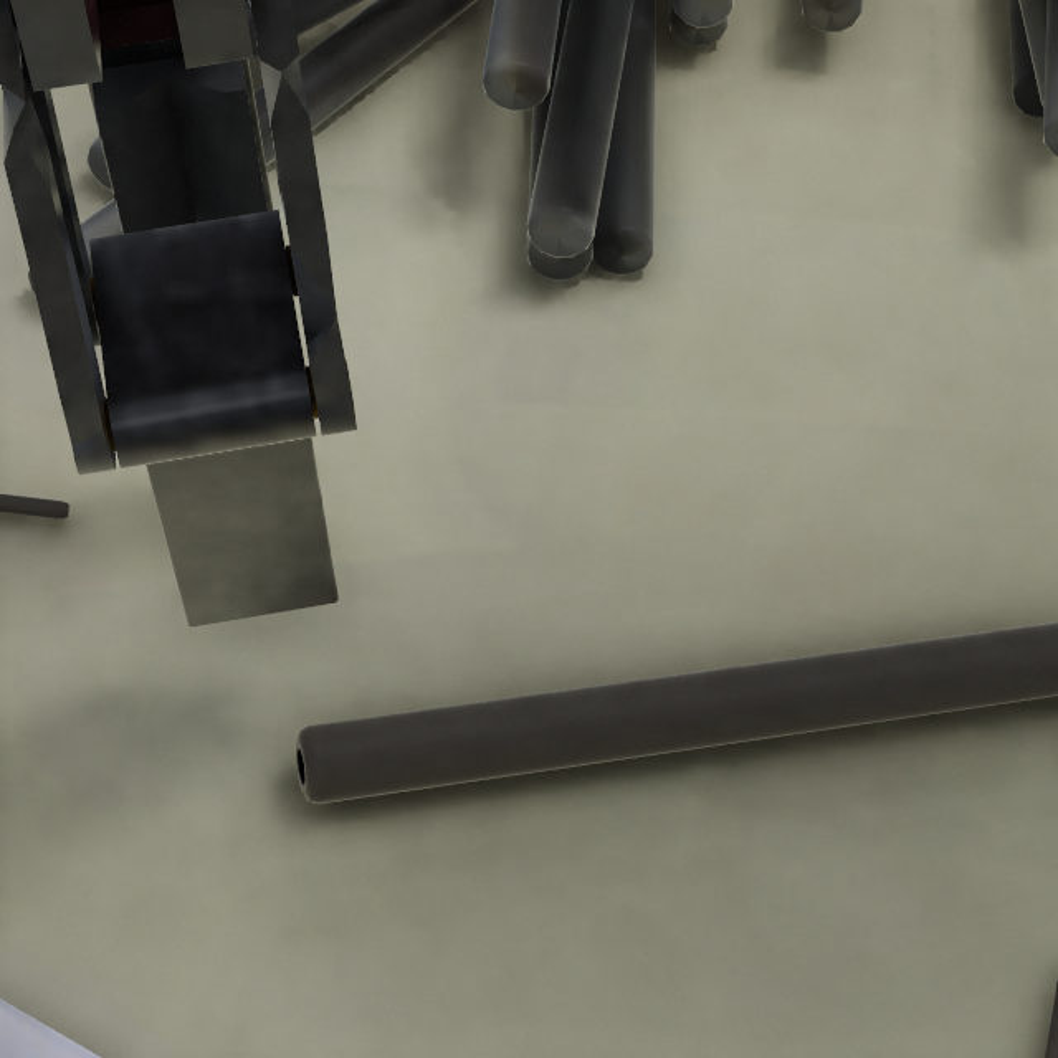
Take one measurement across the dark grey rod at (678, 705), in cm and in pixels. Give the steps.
Actual size ≈ 1.1 cm
Edges: (674, 674), (684, 750)
Size in the image = √((684 - 674)² + (750 - 674)²) = 77 px
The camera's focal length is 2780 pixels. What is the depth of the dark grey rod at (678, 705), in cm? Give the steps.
Depth = focal length × actual size / size in the image = 2780 × 1.1 / 77 = 39.7 cm
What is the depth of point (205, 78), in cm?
35.3
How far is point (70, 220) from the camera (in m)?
0.308
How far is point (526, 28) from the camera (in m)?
0.456
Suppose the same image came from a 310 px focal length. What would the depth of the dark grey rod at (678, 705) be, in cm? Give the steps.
Depth = focal length × actual size / size in the image = 310 × 1.1 / 77 = 4.4 cm
